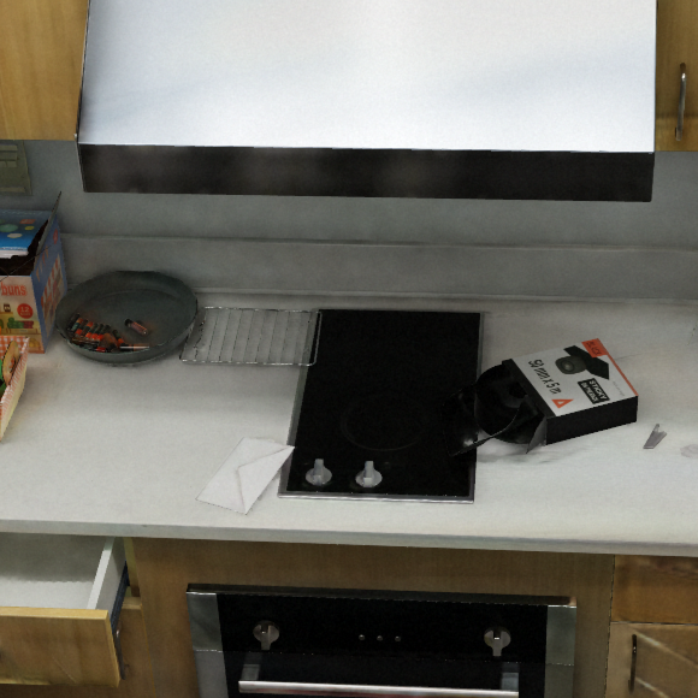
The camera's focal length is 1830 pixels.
Operator: Report the depth value at the product box @ <559, 388>. (Unit: metres)
Robot: 2.90
Operator: Is it more than 6 m from the camera to the white paper @ <255, 459>? Yes or no?
Robot: no
Operator: quick q: the spot at pixel <170, 642> farther from cam than the spot at pixel <195, 124>? Yes or no?
Robot: yes
Operator: Under 1.2 m from the camera, the spot at pixel <615, 563>? Yes or no?
Robot: no
Operator: Out of the spot at pixel <259, 122> and the spot at pixel <602, 336>, which is closer in?
Robot: spot at pixel <259, 122>
Operator: camera to the dark grey pan @ <122, 295> distance pls
(Unit: metres)
Robot: 3.24
Operator: is the spot at pixel <130, 638> closer than 2 m to the camera
Yes or no?
Robot: no
Operator: Checking: how far is the dark grey pan @ <122, 295> from the white paper @ <255, 459> (metres)?
Robot: 0.53
